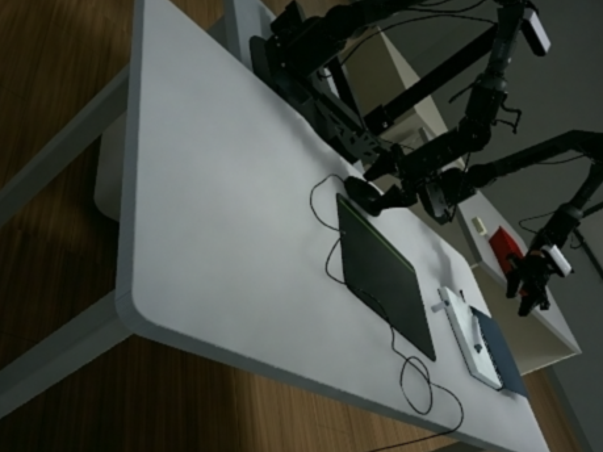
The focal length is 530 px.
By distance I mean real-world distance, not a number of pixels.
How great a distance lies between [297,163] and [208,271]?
0.41 meters

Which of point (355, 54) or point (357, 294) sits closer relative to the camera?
point (357, 294)

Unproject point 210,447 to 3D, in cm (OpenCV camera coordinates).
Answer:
(-24.7, 60.3, 144.3)

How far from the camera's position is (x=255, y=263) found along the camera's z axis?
65.6cm

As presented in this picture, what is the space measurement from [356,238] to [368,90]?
1.71 m

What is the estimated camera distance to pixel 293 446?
1.72 m

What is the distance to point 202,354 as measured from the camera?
530 millimetres

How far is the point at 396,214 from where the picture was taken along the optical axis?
1.26 meters

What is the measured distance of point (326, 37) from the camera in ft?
3.24

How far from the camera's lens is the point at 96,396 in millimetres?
1245

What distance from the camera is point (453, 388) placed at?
3.218ft

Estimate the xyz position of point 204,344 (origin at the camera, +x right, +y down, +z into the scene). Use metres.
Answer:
(-0.095, 0.116, 0.515)

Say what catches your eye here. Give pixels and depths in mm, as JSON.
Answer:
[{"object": "notebook", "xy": [481, 367], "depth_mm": 1117}, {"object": "black mouse", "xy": [352, 185], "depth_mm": 1054}]

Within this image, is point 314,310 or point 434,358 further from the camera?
point 434,358

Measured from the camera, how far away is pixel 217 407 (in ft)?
5.04

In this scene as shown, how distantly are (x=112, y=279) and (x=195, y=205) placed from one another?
957mm

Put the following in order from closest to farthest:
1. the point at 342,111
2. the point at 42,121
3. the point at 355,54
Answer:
the point at 342,111 → the point at 42,121 → the point at 355,54

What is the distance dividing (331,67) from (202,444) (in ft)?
3.79
